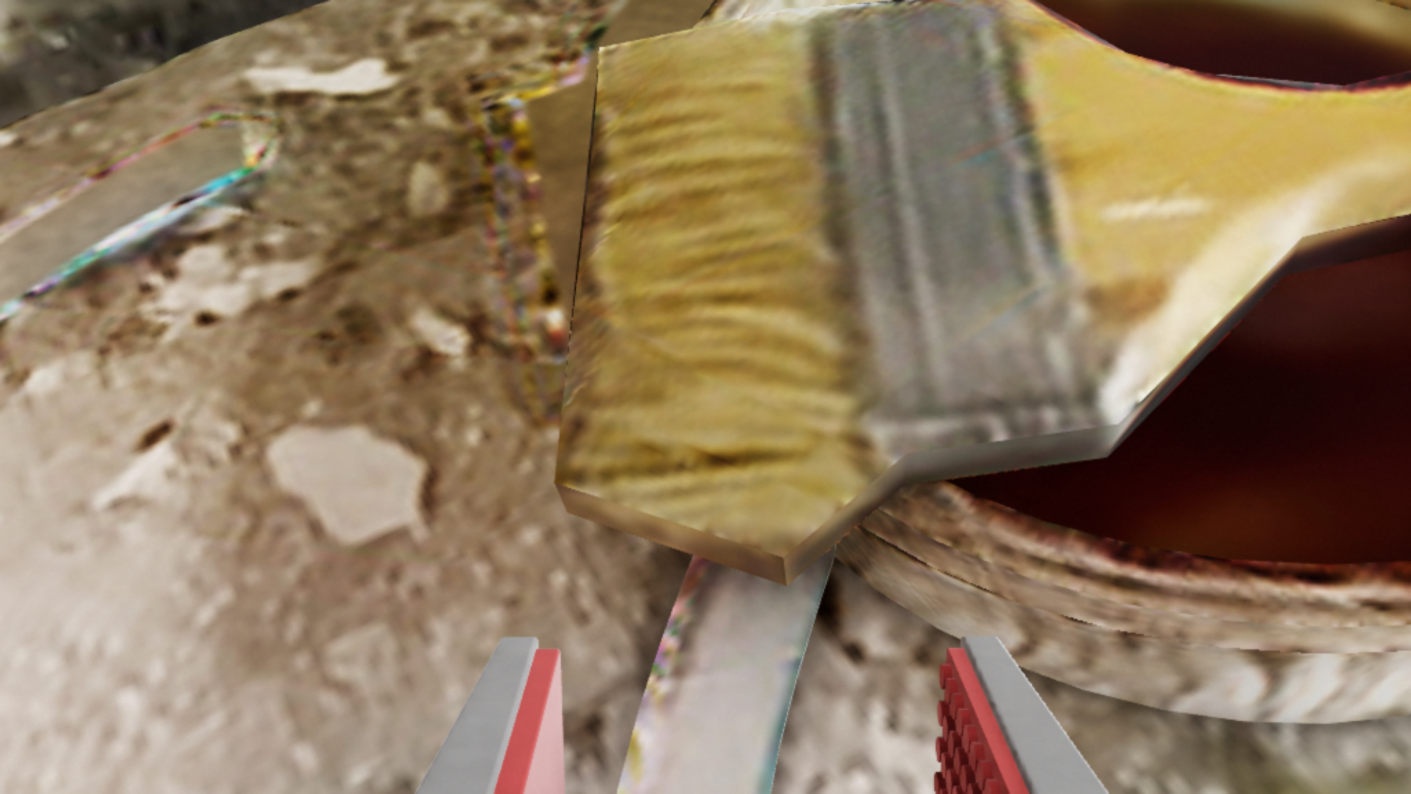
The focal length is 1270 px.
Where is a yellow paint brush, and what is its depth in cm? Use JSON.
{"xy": [831, 181], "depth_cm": 19.9}
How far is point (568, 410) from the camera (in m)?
0.18
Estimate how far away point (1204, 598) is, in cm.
16.5
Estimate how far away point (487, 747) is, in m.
0.14
